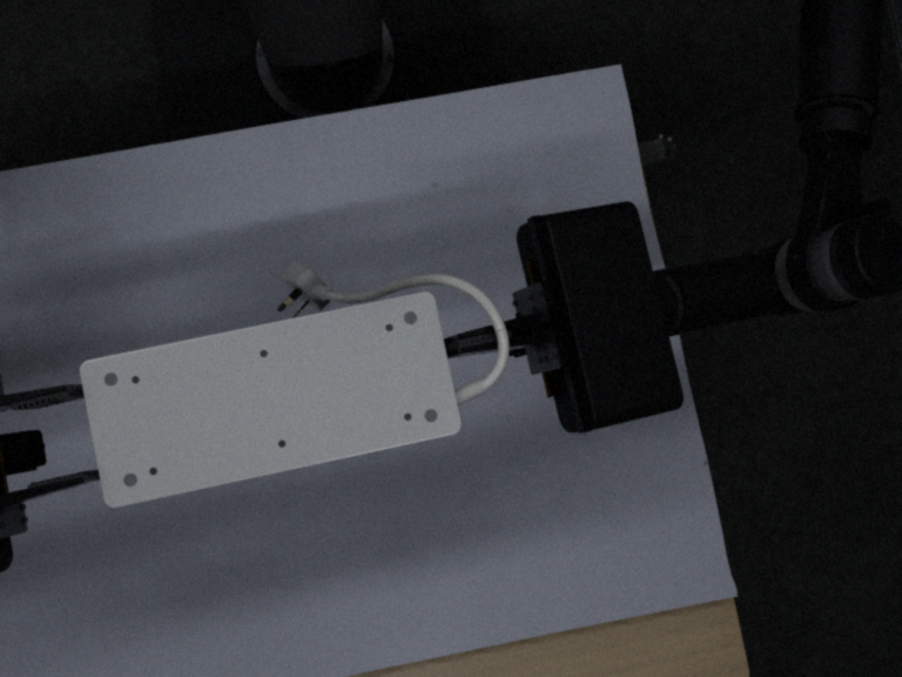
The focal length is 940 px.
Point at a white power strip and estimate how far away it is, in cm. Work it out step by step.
Location: (295, 374)
Edges: (91, 435), (448, 363)
Size in the image = sqrt((448 - 91)**2 + (435 - 363)**2) = 364 px
Actual size ~ 21.9 cm
Distance = focal length * actual size / size in the image = 940 * 21.9 / 364 = 56.6 cm
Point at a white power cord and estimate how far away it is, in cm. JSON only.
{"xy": [316, 288], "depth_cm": 72.4}
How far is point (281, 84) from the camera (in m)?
1.40
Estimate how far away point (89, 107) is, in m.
1.48
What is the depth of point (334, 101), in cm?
140.7
